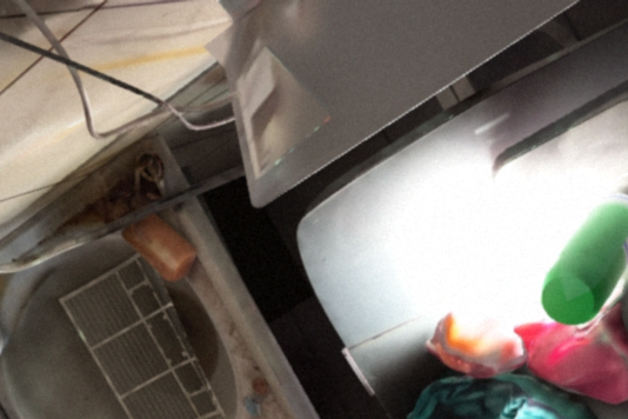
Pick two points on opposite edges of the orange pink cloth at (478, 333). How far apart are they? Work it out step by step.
Physical size ≈ 10.0 cm
Edge pixels: (436, 326), (524, 342)
Apparent size = √((524 - 436)² + (342 - 326)²) = 89 px
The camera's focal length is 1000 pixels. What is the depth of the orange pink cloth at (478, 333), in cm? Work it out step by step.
Depth = focal length · physical size / apparent size = 1000 · 10.0 / 89 = 112.4 cm
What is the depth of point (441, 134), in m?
1.064
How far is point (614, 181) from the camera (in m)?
1.013
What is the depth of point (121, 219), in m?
1.356
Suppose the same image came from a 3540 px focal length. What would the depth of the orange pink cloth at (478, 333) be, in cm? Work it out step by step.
Depth = focal length · physical size / apparent size = 3540 · 10.0 / 89 = 397.8 cm
